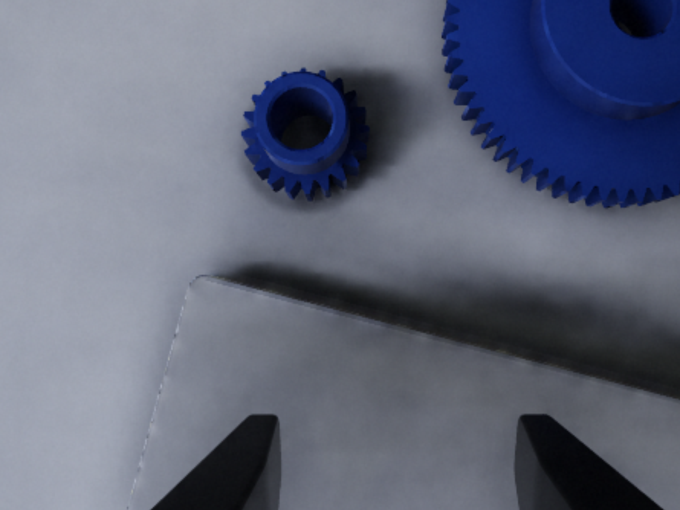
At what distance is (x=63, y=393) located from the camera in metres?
0.156

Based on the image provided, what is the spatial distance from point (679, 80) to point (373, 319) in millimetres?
64

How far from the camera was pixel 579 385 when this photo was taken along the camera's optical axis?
0.141 m

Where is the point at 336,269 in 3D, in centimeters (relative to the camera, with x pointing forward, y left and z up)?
(15.7, 0.1, -0.3)

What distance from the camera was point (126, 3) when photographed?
161 millimetres

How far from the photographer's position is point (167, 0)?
6.32 inches

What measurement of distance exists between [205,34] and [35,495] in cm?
9.0

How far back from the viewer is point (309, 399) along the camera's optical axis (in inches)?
5.58

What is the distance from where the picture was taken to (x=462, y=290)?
0.156 meters

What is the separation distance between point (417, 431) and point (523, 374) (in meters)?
0.020

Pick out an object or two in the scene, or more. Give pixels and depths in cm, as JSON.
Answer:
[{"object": "small blue gear", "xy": [303, 164], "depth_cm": 13.8}]

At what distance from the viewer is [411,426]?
0.463ft

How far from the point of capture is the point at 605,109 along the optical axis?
0.469ft

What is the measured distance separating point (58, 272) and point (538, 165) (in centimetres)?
8.9

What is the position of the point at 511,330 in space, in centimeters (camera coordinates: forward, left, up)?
(15.5, -3.2, -1.4)
